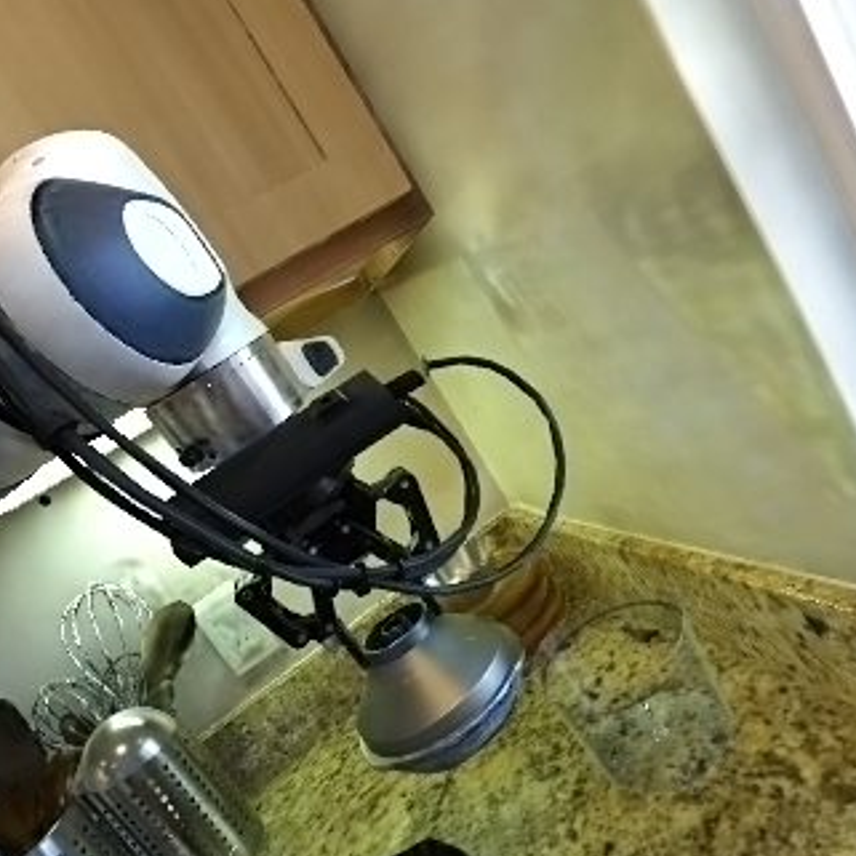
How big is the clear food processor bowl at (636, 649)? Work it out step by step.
Real size ≈ 16.0 cm
Edge pixels: (587, 602), (679, 786)
Apparent size = √((679 - 587)² + (786 - 602)²) = 206 px
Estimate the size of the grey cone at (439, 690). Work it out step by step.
Real size ≈ 10.3 cm
Edge pixels: (431, 773), (447, 613)
Apparent size = √((447 - 431)² + (773 - 613)²) = 161 px
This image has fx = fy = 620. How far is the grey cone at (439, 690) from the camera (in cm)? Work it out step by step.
Depth = focal length · real size / apparent size = 620 · 10.3 / 161 = 39.7 cm
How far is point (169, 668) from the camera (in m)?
0.68
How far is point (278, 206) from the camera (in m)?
0.53
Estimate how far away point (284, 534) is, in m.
0.40
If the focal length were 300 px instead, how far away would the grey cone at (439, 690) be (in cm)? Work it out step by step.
Depth = focal length · real size / apparent size = 300 · 10.3 / 161 = 19.2 cm
